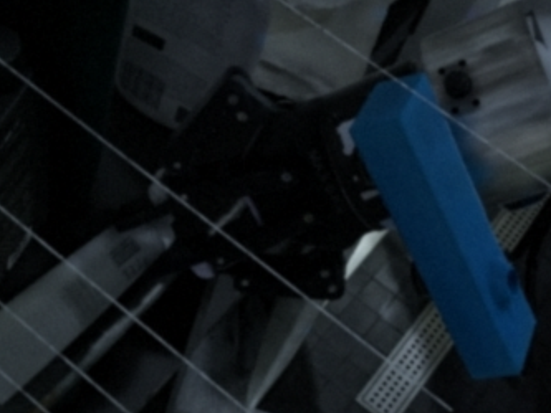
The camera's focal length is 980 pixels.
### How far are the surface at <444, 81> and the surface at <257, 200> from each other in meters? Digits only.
0.117

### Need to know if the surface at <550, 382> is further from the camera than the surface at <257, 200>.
yes

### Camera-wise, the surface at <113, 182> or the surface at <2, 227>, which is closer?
surface at <2, 227>

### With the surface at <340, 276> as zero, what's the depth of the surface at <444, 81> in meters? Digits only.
-0.084

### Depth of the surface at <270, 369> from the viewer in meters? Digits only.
1.317

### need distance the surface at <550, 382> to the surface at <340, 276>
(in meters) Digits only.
1.249

